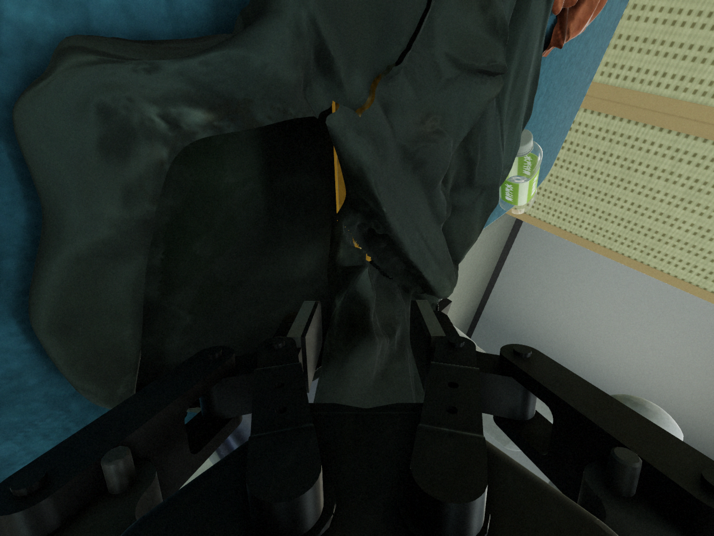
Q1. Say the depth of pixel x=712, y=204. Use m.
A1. About 0.934 m

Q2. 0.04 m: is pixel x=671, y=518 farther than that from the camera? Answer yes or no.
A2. Yes

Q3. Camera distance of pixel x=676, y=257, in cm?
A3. About 107.2 cm

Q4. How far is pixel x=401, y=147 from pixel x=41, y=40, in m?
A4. About 0.160 m

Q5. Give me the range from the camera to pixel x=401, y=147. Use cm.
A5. About 20.5 cm

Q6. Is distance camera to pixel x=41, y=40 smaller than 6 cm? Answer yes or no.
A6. No

